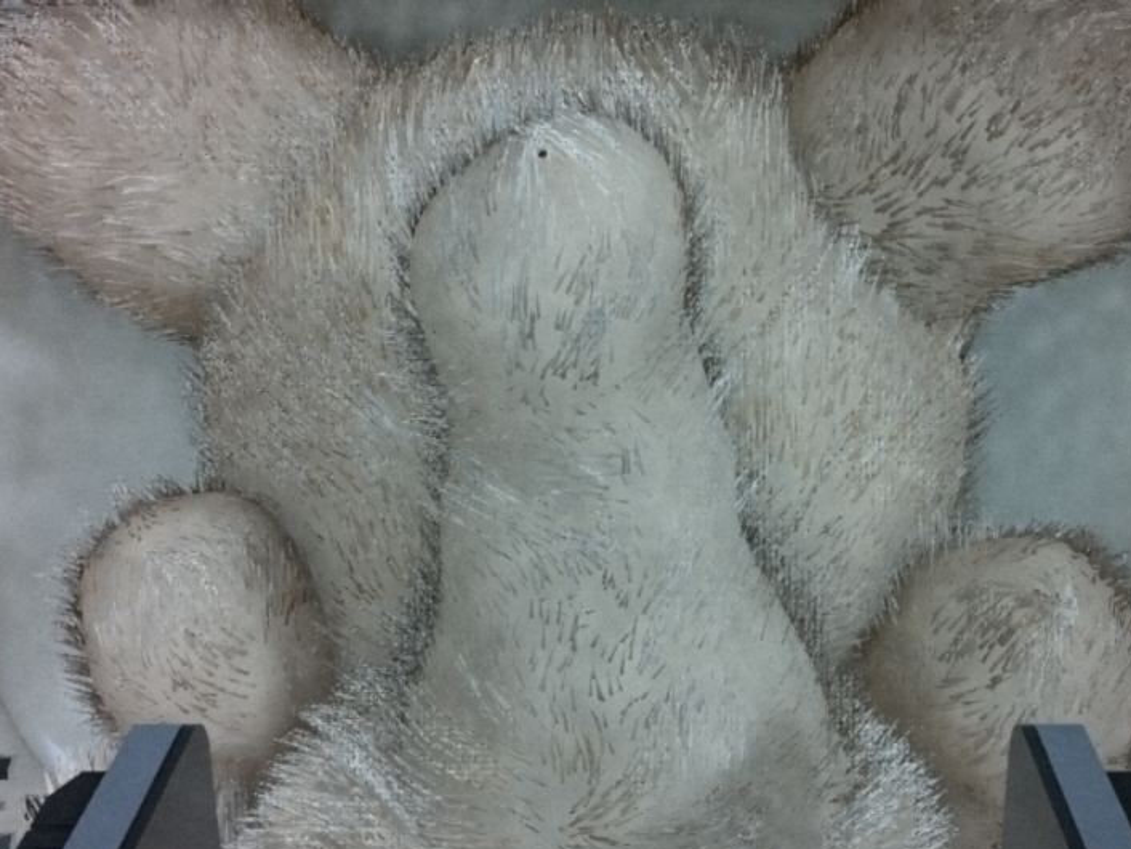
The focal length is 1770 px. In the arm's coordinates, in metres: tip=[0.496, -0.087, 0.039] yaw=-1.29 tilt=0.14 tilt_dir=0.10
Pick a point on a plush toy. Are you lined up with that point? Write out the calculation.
Plush toy: at (465, 768)
Going straight down, the gripper lands at: (611, 725)
Gap right in the picture ≈ -0.018 m
Gap up in the picture ≈ -0.009 m
Picture right, in the arm's axes = (cos(yaw), sin(yaw)) = (cos(-1.29), sin(-1.29)) = (0.277, -0.961)
Picture up, in the arm's axes = (-sin(yaw), cos(yaw)) = (0.961, 0.277)
Move = gap right × picture right + gap up × picture up = -0.018 × (0.277, -0.961) + (-0.009) × (0.961, 0.277) = (-0.014, 0.015) m
New position = tip + move = (0.496, -0.087) + (-0.014, 0.015) = (0.482, -0.072) m
Length of the move = √((-0.014)² + 0.015²) = 0.021 m
Lined up (within 0.02 m)? 0.021 ≥ 0.02, so no
